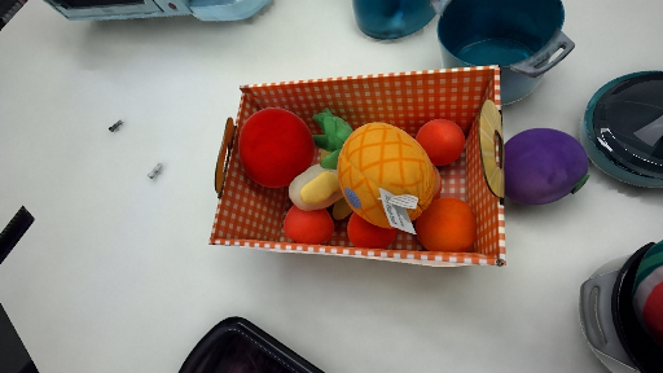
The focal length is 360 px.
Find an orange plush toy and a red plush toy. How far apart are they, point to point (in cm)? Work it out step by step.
Orange plush toy: pixel (404, 180), depth ≈ 28.7 cm
Red plush toy: pixel (271, 144), depth ≈ 34.1 cm
Offset in the image plane ≈ 12.0 cm
Depth offset = 34.1 − 28.7 = 5.4 cm
Distance = √(offset in the image plane² + depth offset²) = √(12.0² + 5.4²) = 13.2 cm
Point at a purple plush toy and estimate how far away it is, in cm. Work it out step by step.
Position in the image: (562, 171)
Edge pixels: (546, 128), (546, 203)
Size in pixels = 203 − 128 = 75 px
Real size ≈ 6.8 cm
Depth = focal length × real size ÷ size in pixels = 360 × 6.8 ÷ 75 = 32.6 cm
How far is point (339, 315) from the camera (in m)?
0.38
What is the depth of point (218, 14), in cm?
58.9
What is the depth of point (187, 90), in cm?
58.3
